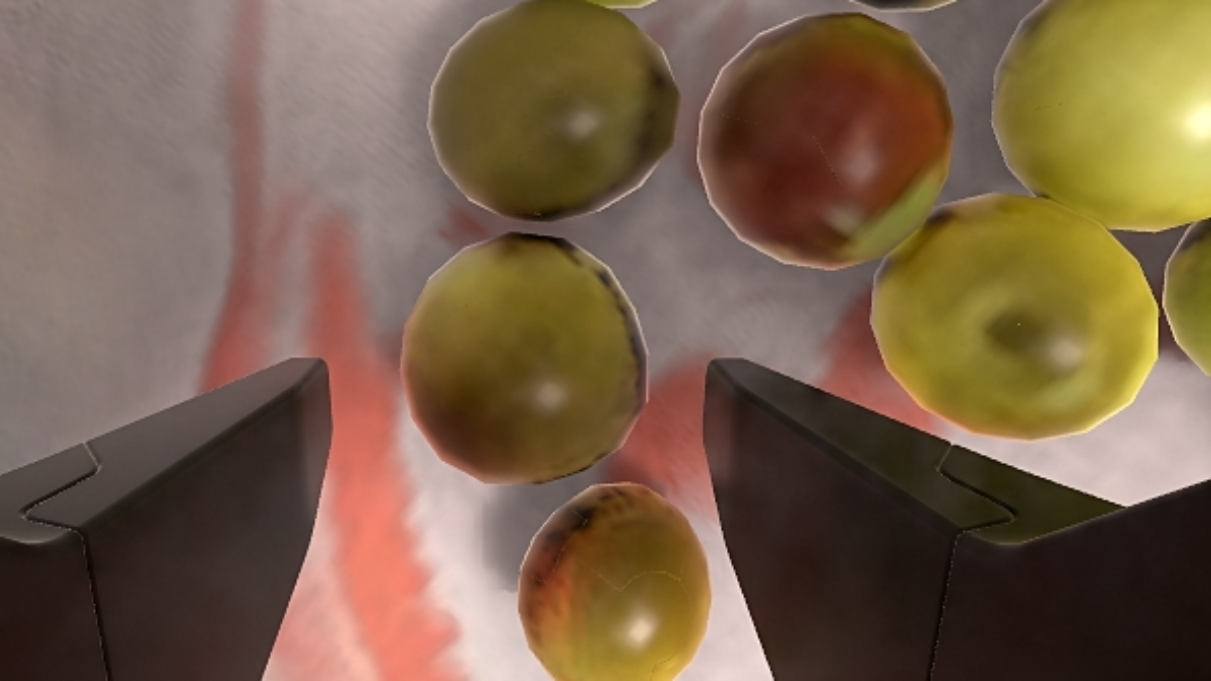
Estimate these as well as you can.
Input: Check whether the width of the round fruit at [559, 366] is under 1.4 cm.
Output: No
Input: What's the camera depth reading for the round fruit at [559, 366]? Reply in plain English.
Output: The camera is 10.6 cm from the round fruit at [559, 366].
